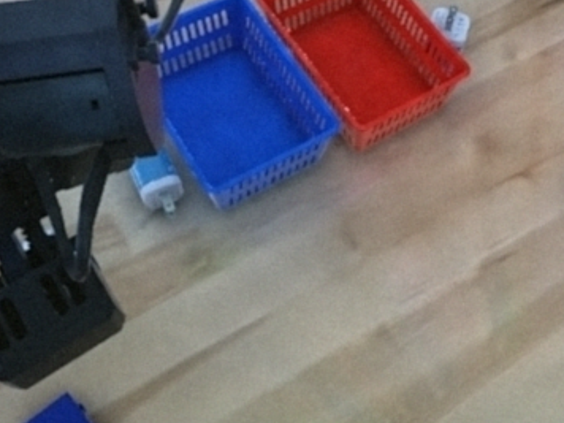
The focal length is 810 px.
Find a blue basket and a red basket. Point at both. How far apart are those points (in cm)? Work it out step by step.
Blue basket: pixel (209, 130), depth ≈ 63.7 cm
Red basket: pixel (363, 59), depth ≈ 68.9 cm
Offset in the image plane ≈ 13.4 cm
Depth offset = 68.9 − 63.7 = 5.2 cm
Total distance = √(offset in the image plane² + depth offset²) = √(13.4² + 5.2²) = 14.4 cm
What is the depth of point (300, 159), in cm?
60.1
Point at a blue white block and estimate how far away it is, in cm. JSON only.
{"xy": [156, 189], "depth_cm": 57.7}
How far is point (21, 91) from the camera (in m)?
0.29
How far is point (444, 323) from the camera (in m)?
0.58
